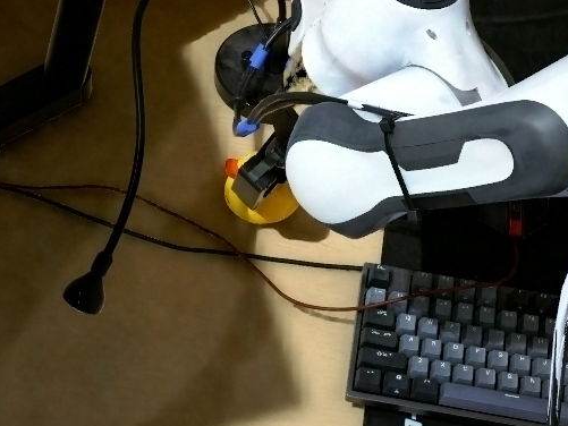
Query: At what distance from the camera does pixel column 134, row 22 appear? Tell me briefly.
Result: That's 1.155 meters.
Query: Checking: how far is the black gooseneck desk lamp at column 77, row 294 from my camera right now? Tell me briefly.
Result: 1.112 meters from the camera.
Query: What's the distance to pixel column 328, row 205 from the camera position? Tell me briefly.
Result: Its depth is about 1.009 meters.
Query: So how far away from us is pixel column 192, row 224 in this picture? Tell me briefly.
Result: Its depth is about 1.332 meters.
